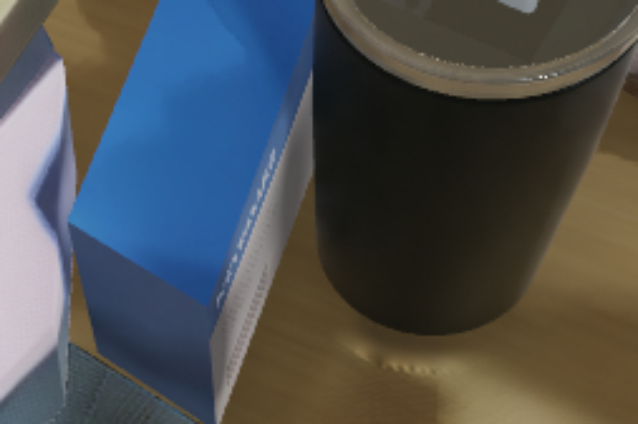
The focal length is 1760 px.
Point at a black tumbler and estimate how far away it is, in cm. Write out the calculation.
Location: (505, 170)
Opposite edges: (312, 149), (577, 190)
Apparent size = sqrt((577 - 312)**2 + (190 - 149)**2) = 268 px
Actual size ~ 7.7 cm
Distance = focal length * actual size / apparent size = 1760 * 7.7 / 268 = 50.6 cm
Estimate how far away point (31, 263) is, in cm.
52.6
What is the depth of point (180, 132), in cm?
51.7
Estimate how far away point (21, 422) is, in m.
0.536
